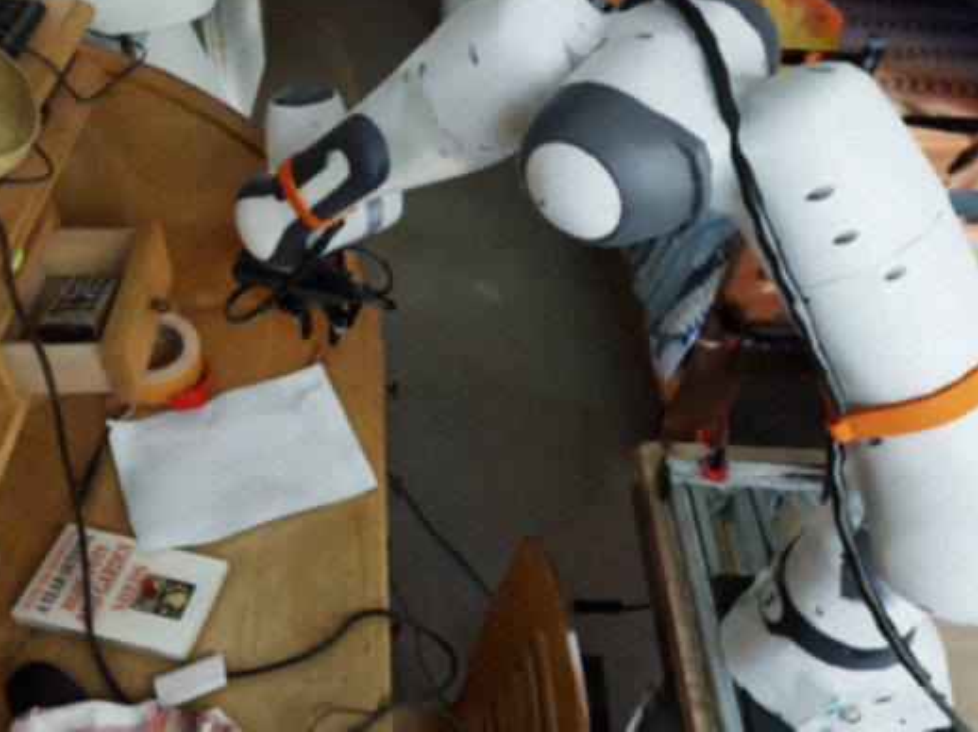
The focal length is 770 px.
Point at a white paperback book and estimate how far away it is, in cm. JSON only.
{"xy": [131, 608], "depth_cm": 77.8}
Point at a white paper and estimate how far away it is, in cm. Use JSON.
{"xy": [310, 457], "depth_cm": 95.0}
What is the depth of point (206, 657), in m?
0.768
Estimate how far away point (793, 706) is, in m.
0.708
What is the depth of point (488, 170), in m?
2.841
